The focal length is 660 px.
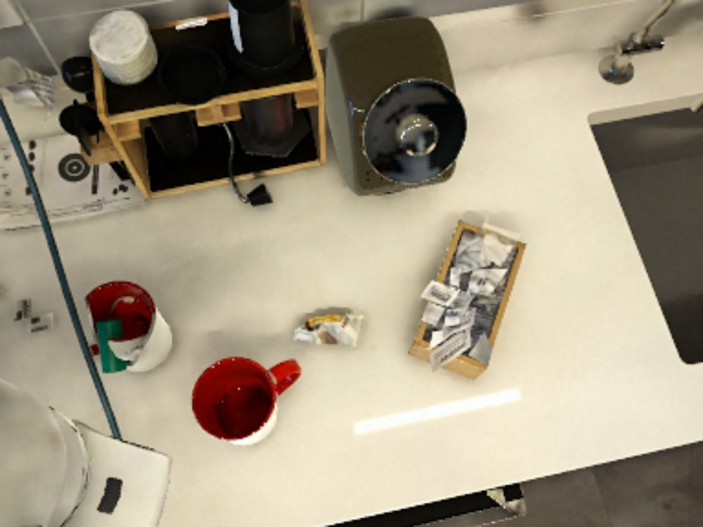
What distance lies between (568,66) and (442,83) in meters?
0.35

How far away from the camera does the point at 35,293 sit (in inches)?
33.76

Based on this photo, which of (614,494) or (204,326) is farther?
(614,494)

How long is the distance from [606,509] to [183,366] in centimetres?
122.9

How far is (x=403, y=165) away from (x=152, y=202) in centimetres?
35.6

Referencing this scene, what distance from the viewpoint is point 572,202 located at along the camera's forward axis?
92.9 cm

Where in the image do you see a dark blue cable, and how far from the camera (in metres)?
[112,425], 0.733 metres

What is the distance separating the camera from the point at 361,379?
829 mm

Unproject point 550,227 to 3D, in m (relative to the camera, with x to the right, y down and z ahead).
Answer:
(0.273, -0.049, 0.914)

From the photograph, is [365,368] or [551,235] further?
[551,235]

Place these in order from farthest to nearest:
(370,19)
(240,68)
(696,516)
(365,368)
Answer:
(696,516)
(370,19)
(365,368)
(240,68)

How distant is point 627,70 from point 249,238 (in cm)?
62.0

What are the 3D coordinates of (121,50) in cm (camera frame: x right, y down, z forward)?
(-24.8, -23.0, 71.8)

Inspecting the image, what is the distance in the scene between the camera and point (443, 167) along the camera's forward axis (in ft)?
2.66

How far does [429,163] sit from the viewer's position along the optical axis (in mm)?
803

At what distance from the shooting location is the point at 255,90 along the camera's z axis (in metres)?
0.75

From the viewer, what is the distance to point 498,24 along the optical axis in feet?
3.03

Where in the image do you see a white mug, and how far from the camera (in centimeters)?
[238, 399], 80.9 centimeters

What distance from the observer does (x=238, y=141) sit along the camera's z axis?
0.93 m
